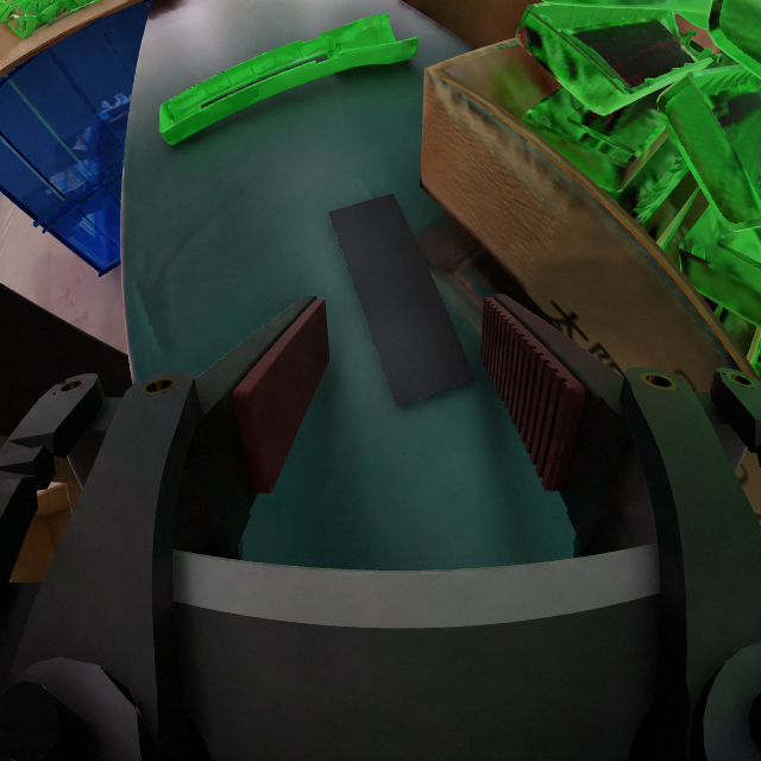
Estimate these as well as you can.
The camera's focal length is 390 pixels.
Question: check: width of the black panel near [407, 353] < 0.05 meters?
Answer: yes

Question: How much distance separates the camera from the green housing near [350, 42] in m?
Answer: 0.19 meters

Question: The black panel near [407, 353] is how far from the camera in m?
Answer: 0.14 meters

